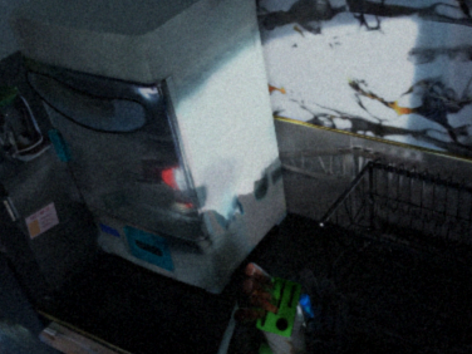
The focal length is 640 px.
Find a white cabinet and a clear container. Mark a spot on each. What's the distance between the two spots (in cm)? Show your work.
White cabinet: at (137, 111), depth ~ 122.8 cm
Clear container: at (18, 134), depth ~ 147.2 cm
Gap across the image ~ 33.2 cm
Depth gap = 147.2 - 122.8 = 24.4 cm
Straight-line distance = sqrt(gap across the image**2 + depth gap**2) = sqrt(33.2**2 + 24.4**2) = 41.2 cm
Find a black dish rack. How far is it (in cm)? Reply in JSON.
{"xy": [468, 270], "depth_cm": 113.2}
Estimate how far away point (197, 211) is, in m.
1.39
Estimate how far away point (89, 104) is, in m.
1.29
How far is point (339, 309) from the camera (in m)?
1.20
